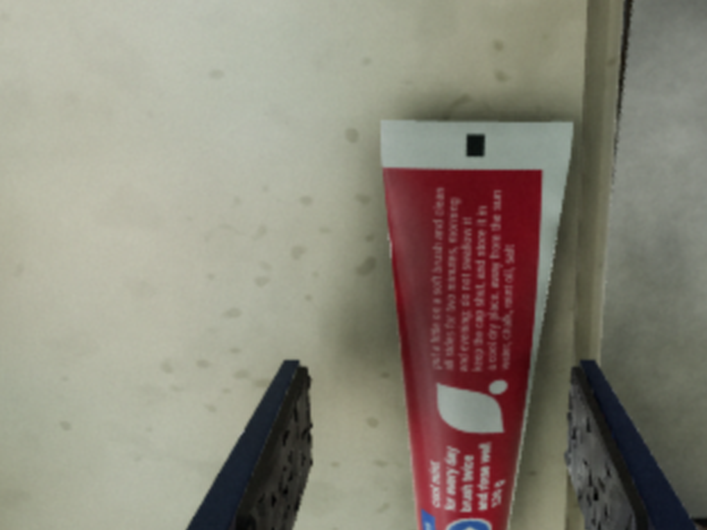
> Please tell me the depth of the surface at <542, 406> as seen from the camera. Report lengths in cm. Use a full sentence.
Relative to the camera, the surface at <542, 406> sits at a depth of 17.7 centimeters.
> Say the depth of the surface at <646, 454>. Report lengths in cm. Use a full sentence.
The surface at <646, 454> has a depth from the camera of 11.8 centimeters.
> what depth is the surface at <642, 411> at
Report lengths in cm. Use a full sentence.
The picture puts the surface at <642, 411> at a depth of 36.4 centimeters.
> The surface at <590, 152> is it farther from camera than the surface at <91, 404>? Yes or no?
No.
